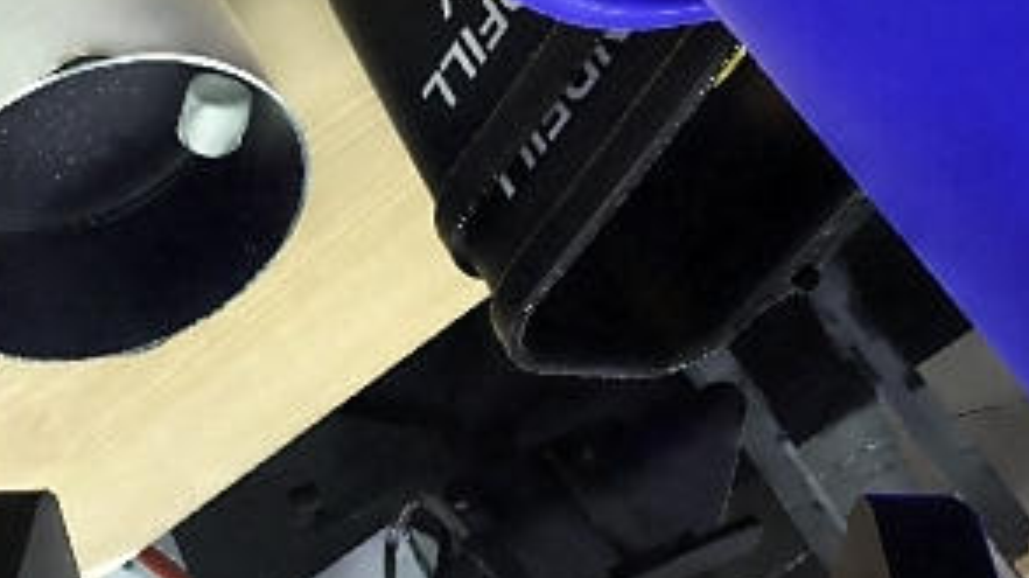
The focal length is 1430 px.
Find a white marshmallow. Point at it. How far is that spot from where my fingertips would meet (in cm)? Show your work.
Where the fingertips would meet: at (458, 540), depth ≈ 10.1 cm
White marshmallow: at (211, 134), depth ≈ 62.2 cm
Ahead = object depth − fingertip depth = 62.2 − 10.1 = 52.1 cm
Right of the fingertips ≈ -10.6 cm
Down from the fingertips ≈ -12.6 cm
Total distance = √(ahead² + right² + down²) = √(52.1² + (-10.6)² + (-12.6)²) = 54.6 cm
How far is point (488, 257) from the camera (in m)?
0.510
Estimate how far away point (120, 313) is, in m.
0.635
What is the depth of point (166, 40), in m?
0.514
